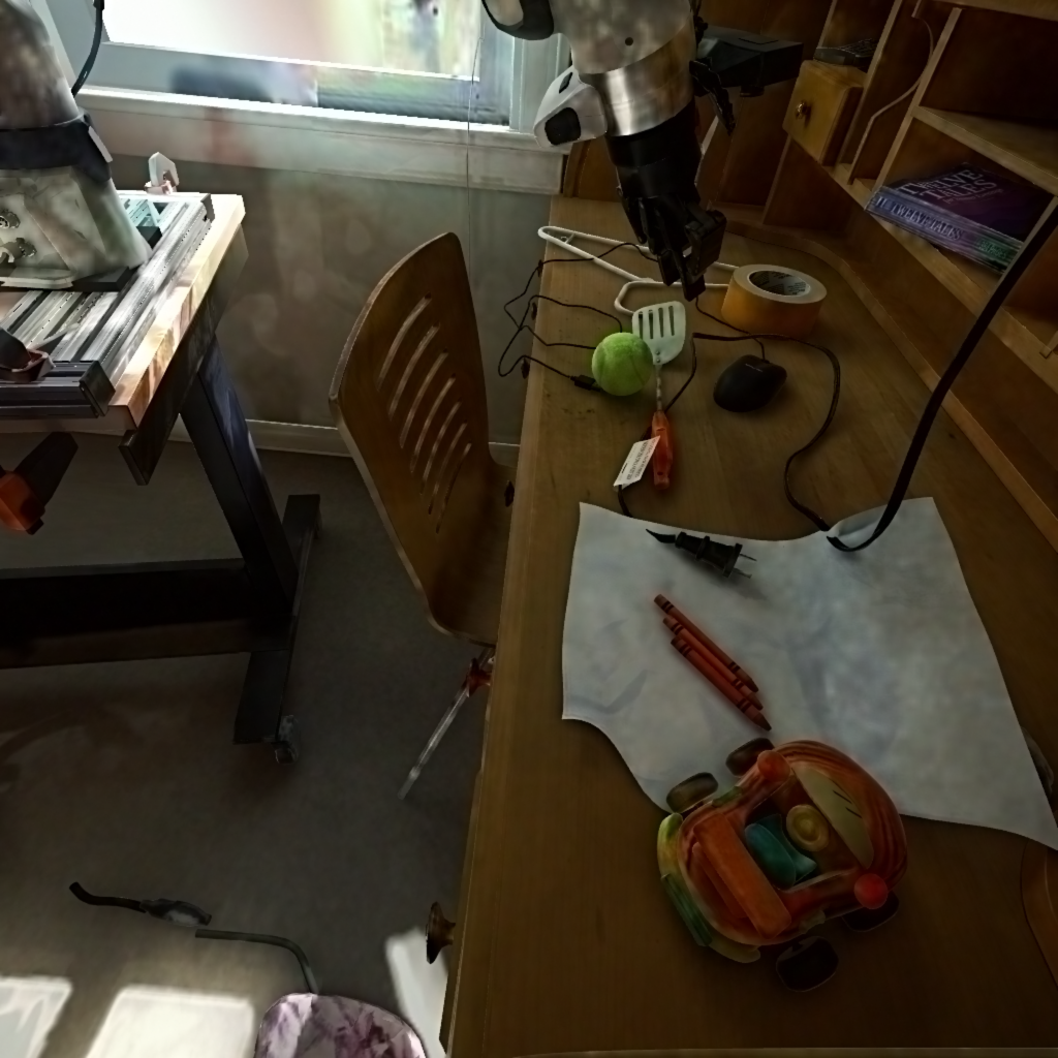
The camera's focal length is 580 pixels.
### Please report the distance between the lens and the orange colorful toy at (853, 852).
~25.8 centimetres

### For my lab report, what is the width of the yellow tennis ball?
~6.1 centimetres

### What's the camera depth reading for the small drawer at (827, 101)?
~74.4 centimetres

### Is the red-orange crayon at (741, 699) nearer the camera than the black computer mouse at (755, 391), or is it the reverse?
The red-orange crayon

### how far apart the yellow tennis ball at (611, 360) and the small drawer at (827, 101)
~51.1 centimetres

